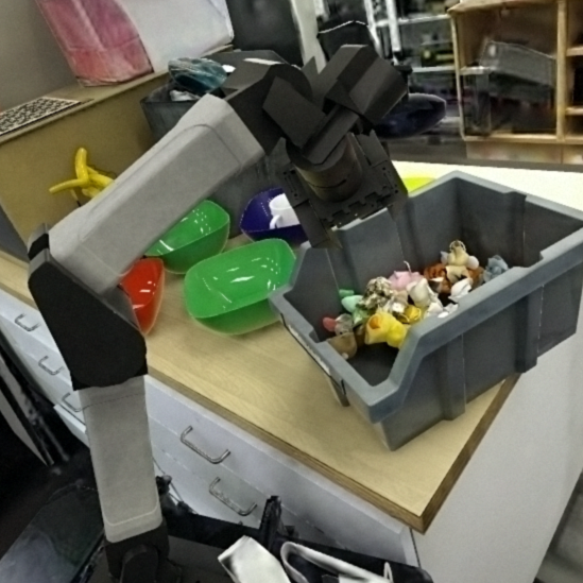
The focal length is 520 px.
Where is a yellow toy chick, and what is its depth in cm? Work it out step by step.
Location: (386, 328)
Edges: (381, 341), (385, 312)
Size in pixels = sqrt((385 - 381)^2 + (341 - 312)^2) = 29 px
Real size ≈ 4.2 cm
Distance = focal length * real size / size in pixels = 520 * 4.2 / 29 = 75.3 cm
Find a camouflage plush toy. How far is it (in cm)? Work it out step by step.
Location: (376, 296)
Edges: (365, 289), (403, 312)
Size in pixels = sqrt((403 - 365)^2 + (312 - 289)^2) = 44 px
Real size ≈ 6.5 cm
Distance = focal length * real size / size in pixels = 520 * 6.5 / 44 = 76.8 cm
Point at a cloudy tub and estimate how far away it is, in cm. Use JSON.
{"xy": [104, 0], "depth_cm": 122.0}
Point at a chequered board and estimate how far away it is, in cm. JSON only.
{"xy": [11, 123], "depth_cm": 117.7}
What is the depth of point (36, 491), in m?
1.89
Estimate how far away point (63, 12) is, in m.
1.28
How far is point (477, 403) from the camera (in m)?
0.65
